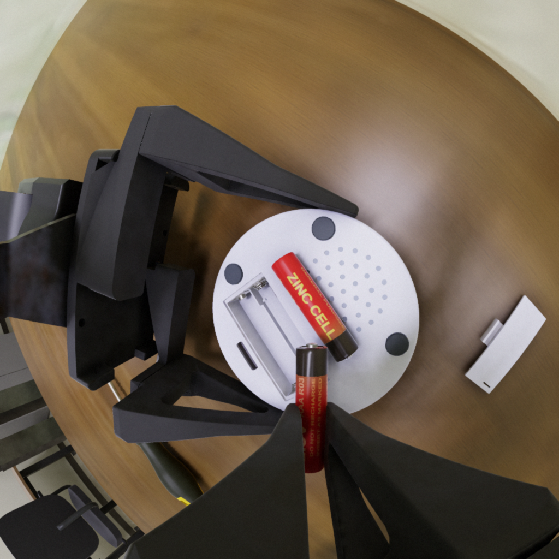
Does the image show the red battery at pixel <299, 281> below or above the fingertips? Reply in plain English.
In the image, the red battery at pixel <299, 281> is above the fingertips.

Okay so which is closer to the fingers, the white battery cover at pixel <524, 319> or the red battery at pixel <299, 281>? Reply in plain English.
the red battery

